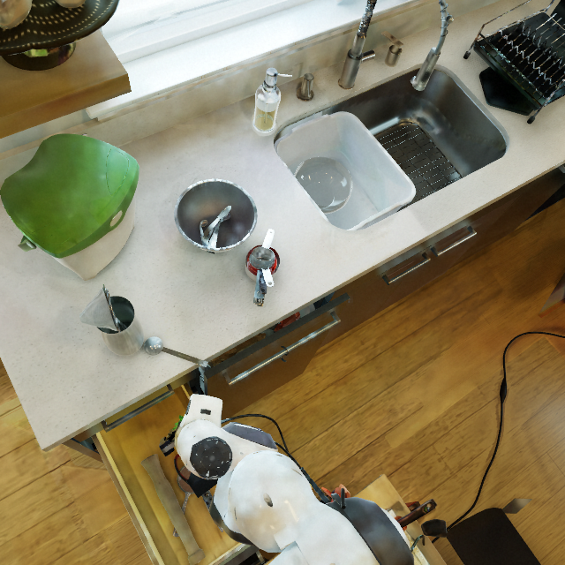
Operator: Tell me how far it is between the silver strainer at pixel 105,315 and the wooden rolling pin at pixel 163,491.
Robot: ~1.9 ft
Operator: Can you tell how much farther the camera is from the metal utensil at pixel 226,215 than from the silver strainer at pixel 105,315?
Robot: ~1.1 ft
Operator: Which is further off, the dish rack at pixel 512,51 or the glass soap dispenser at pixel 267,108?
Robot: The dish rack
Operator: Say which is nearer to the lens: the spot at 18,426 or the wooden rolling pin at pixel 163,491.
Robot: The wooden rolling pin at pixel 163,491
Operator: From this vantage point, how far off is the spot at 514,38?
Robot: ~5.6 ft
Operator: Find the distance between the spot at 21,219 and the glass soap dispenser at pixel 267,108.
Robot: ~2.2 ft
Operator: Can you tell me whether the spot at 562,30 or the spot at 330,350 is closer to the camera?
Robot: The spot at 562,30
